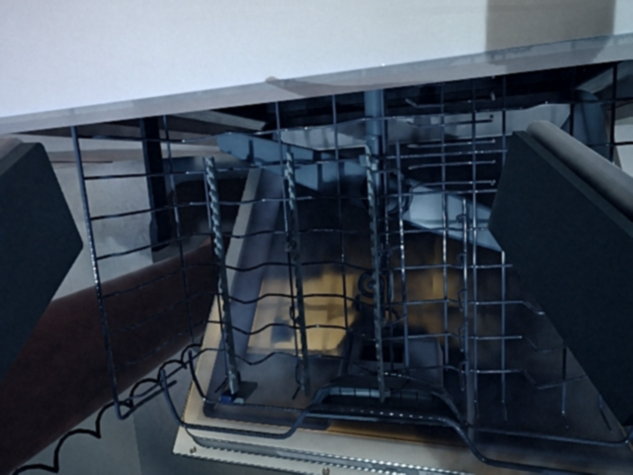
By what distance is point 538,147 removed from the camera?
0.223ft

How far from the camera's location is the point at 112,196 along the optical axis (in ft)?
3.963

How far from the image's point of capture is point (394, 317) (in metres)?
0.595

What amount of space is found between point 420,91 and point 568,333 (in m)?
0.775

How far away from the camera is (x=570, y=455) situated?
0.441 m

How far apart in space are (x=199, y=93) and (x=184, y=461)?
1.397 metres

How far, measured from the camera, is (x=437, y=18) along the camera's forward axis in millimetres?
130

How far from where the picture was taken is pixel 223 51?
15.1 centimetres

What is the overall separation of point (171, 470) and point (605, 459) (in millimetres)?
1252

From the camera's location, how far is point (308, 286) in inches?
25.74

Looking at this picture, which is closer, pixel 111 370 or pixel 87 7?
pixel 87 7

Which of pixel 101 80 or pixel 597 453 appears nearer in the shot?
pixel 101 80

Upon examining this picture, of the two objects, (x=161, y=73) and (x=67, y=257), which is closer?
(x=67, y=257)

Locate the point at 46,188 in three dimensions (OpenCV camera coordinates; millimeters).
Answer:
(-44, -8, 71)

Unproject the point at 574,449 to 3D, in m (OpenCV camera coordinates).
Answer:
(0.267, 0.220, 0.446)

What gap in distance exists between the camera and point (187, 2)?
152 mm

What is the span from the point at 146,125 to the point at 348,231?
252mm
